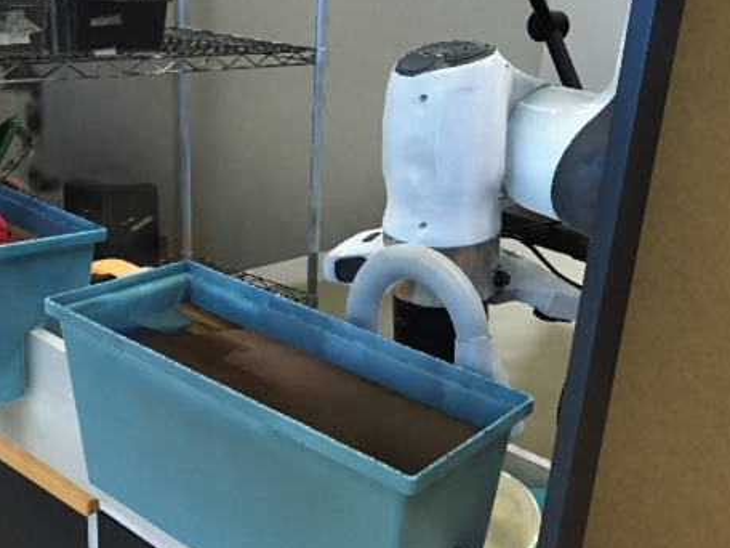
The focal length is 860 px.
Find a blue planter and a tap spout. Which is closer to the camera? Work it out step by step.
Blue planter: pixel (295, 438), depth ≈ 38.0 cm
Tap spout: pixel (487, 362), depth ≈ 45.0 cm
Comparison: 38.0 < 45.0
Answer: blue planter
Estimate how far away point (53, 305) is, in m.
0.47
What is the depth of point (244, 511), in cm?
42.7
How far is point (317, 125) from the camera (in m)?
1.99
